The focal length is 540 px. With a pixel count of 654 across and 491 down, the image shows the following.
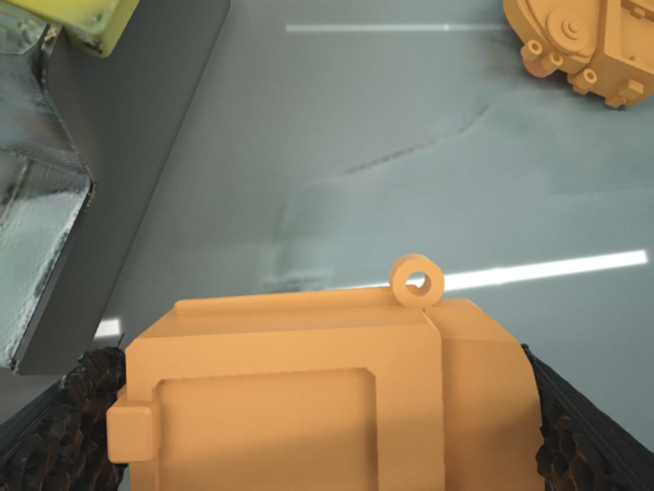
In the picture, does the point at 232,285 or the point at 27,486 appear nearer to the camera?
the point at 27,486

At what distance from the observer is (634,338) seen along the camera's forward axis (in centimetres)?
28.5

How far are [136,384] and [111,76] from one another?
9.2cm

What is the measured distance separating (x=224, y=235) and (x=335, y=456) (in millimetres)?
177

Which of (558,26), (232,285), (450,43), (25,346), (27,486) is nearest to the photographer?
(27,486)

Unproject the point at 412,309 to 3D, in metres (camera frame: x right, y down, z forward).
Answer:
(0.014, 0.010, 0.087)

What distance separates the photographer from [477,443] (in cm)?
8.5

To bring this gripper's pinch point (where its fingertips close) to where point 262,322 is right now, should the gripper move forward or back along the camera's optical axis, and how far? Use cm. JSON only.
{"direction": "back", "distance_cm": 2.0}

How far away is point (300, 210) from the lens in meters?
0.258

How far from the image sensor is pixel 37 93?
114 mm

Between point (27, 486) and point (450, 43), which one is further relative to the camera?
point (450, 43)

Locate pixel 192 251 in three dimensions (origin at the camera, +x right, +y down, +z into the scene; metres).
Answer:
(-0.060, 0.003, 0.243)

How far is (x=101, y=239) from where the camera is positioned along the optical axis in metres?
0.184

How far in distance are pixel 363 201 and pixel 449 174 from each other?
50mm

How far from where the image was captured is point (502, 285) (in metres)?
0.274

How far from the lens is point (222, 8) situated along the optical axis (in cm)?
25.3

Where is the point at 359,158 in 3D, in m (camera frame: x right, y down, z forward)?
(0.016, -0.044, 0.271)

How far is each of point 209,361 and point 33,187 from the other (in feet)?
0.358

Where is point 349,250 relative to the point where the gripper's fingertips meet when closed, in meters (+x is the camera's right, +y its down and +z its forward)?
(0.013, -0.021, 0.156)

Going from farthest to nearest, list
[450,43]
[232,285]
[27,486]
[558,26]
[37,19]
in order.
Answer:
[450,43] > [558,26] > [232,285] > [37,19] > [27,486]

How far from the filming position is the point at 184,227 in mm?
245

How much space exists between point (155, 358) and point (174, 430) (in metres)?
0.012

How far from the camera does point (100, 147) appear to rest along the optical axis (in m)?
0.150

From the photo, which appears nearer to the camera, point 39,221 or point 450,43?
point 39,221

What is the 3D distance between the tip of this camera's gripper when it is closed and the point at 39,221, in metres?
0.100

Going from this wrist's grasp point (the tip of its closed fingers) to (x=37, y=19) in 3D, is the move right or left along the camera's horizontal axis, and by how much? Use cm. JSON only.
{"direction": "left", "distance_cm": 5.3}

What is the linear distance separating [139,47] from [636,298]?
0.892ft
